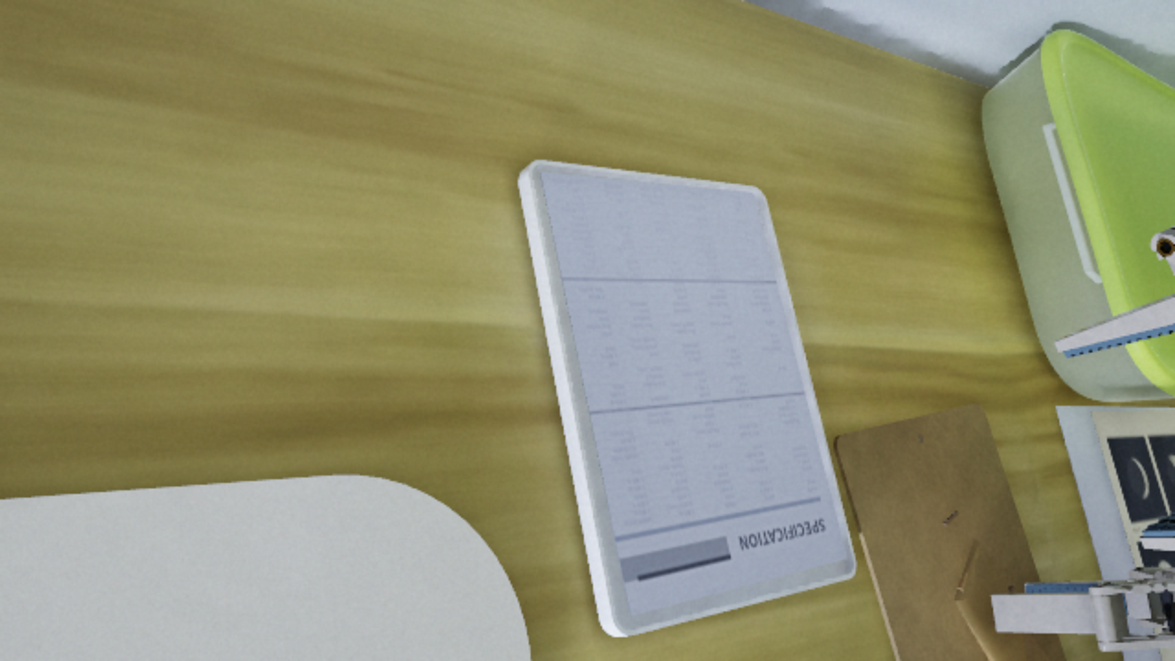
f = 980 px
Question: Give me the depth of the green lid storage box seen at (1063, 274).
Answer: I'd say 697mm.

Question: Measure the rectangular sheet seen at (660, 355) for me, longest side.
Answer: About 207mm, I think.

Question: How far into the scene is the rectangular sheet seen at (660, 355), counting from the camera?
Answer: It's roughly 478mm from the lens.

